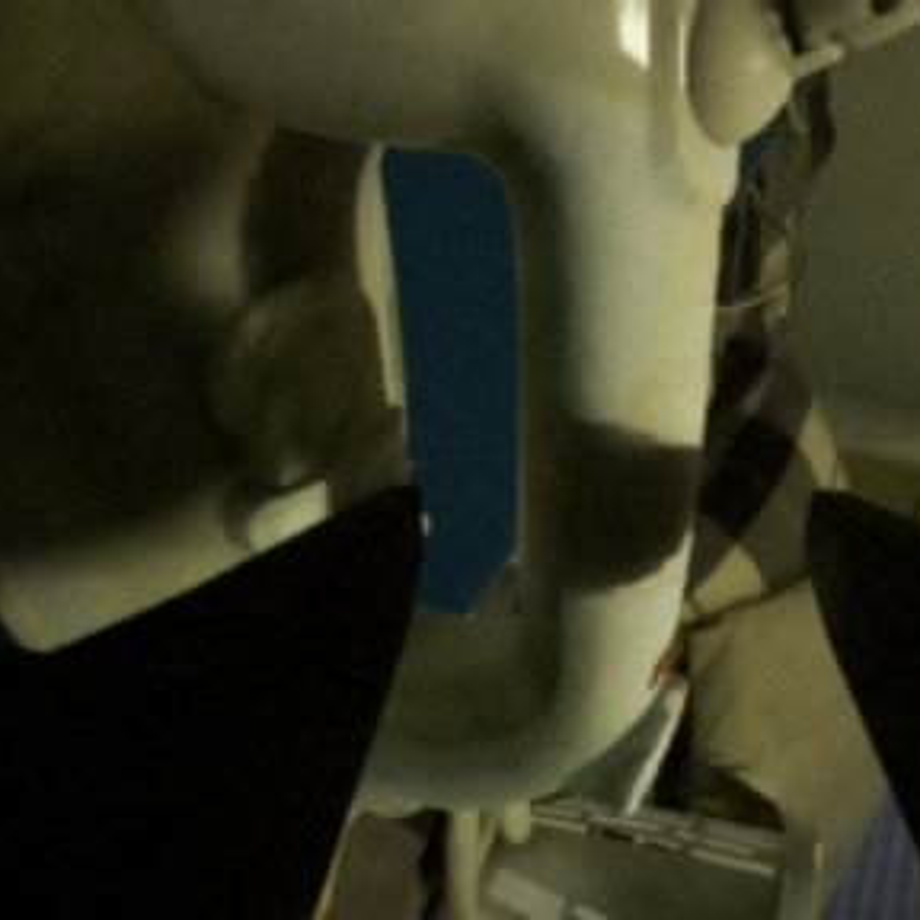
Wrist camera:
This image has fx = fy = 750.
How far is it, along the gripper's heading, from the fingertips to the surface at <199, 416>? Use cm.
2.1

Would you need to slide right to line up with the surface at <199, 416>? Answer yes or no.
No.

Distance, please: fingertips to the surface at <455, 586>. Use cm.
23.1

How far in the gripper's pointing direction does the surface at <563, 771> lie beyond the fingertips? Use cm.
0.7

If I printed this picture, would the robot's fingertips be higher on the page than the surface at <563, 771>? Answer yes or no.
Yes.

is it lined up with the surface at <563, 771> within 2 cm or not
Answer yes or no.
No.

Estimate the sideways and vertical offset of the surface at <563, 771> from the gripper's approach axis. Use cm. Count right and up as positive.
(-0.7, -5.8)

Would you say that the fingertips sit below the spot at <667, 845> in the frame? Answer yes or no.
No.

